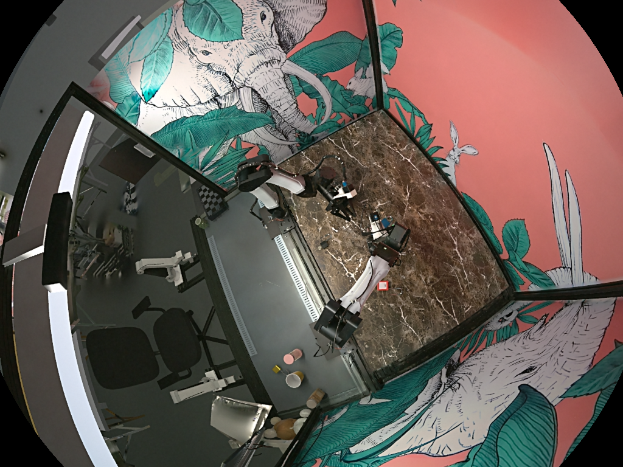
closer one (point (x=135, y=309), point (x=315, y=284)) ... Point (x=315, y=284)
estimated depth of point (x=351, y=242) ... 100.1 centimeters
direct distance the checkered board near (x=212, y=211)–point (x=315, y=284) ... 68.2 centimeters
